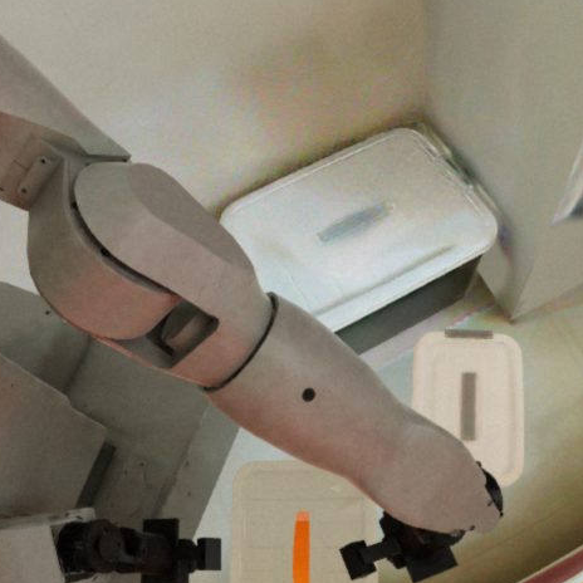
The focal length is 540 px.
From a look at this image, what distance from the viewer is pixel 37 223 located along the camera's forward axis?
13.26 inches

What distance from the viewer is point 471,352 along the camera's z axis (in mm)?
926

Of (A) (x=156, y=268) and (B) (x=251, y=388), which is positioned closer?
(A) (x=156, y=268)

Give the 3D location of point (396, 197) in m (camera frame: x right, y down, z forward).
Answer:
(0.196, -0.176, 0.988)

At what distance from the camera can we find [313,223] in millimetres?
990

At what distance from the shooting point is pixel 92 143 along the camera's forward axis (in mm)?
358

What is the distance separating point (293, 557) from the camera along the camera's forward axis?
77.1cm

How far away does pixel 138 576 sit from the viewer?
2.458 feet

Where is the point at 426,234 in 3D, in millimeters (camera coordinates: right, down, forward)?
(241, -103, 940)

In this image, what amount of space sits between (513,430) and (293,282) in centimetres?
46.1

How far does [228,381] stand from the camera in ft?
1.266

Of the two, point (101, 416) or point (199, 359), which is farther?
point (101, 416)

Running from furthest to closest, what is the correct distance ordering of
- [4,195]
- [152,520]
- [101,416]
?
[101,416]
[152,520]
[4,195]

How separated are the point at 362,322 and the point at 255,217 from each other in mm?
282

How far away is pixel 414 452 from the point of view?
43.7cm

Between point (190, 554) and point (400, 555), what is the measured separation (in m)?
0.263

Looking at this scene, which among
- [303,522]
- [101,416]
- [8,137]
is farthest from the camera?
[101,416]

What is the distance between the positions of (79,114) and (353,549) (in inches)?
20.97

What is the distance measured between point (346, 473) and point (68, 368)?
66.0cm

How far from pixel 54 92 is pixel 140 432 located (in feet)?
2.116

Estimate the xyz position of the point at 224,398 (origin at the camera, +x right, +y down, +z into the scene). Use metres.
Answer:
(-0.049, 0.078, 0.383)

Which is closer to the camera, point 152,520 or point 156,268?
point 156,268

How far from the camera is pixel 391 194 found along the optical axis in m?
0.994
